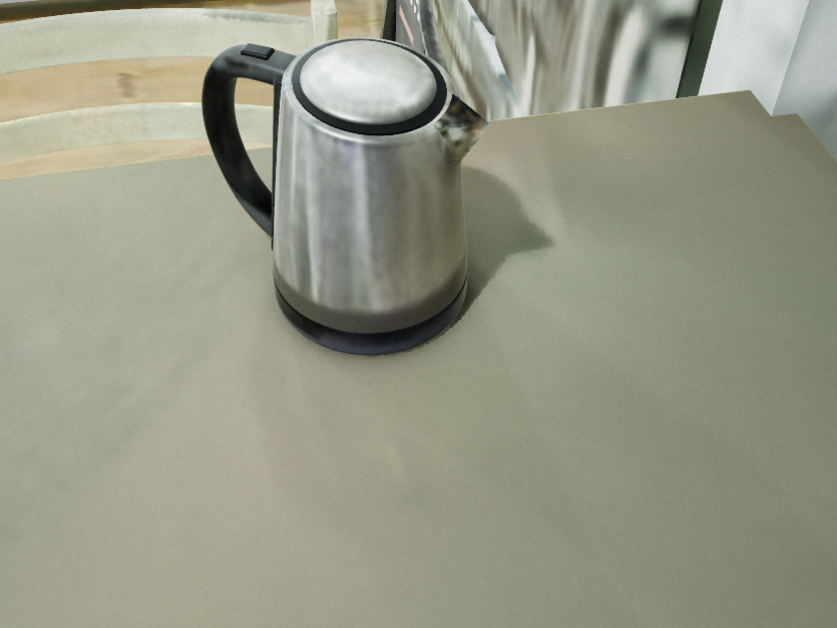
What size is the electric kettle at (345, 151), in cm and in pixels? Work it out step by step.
True size ≈ 19.1 cm
Edge pixels: (345, 38), (345, 330)
Apparent size = 330 - 38 = 292 px
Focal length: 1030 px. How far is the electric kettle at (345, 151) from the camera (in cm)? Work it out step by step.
Depth = focal length × true size / apparent size = 1030 × 19.1 / 292 = 67.4 cm
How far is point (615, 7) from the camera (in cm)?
103.3
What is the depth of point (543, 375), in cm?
69.6
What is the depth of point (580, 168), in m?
0.857
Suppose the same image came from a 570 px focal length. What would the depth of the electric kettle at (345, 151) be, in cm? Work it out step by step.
Depth = focal length × true size / apparent size = 570 × 19.1 / 292 = 37.3 cm
